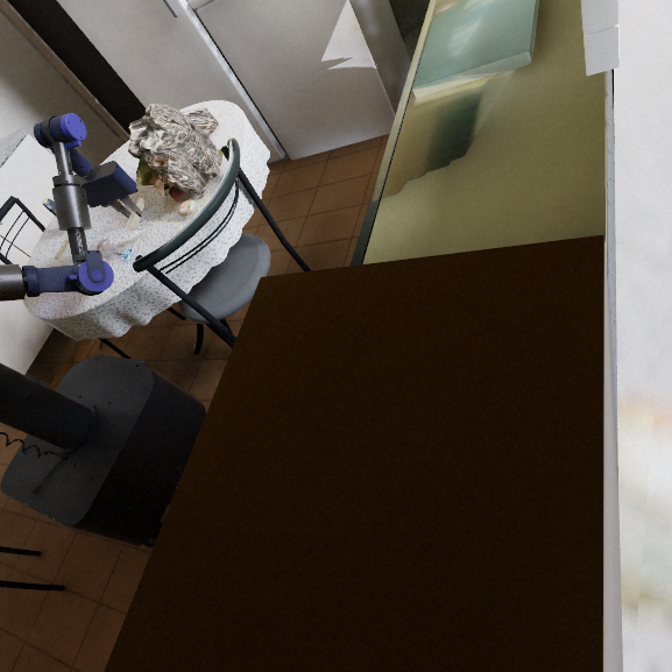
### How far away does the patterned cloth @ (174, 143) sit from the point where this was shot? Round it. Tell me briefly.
138 cm.

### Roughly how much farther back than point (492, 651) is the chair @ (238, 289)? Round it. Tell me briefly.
Roughly 112 cm.

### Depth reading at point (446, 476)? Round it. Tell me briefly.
Depth: 55 cm.

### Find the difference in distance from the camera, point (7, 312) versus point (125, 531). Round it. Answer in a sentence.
I'd say 96 cm.

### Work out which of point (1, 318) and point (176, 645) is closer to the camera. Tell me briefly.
Point (176, 645), I think.

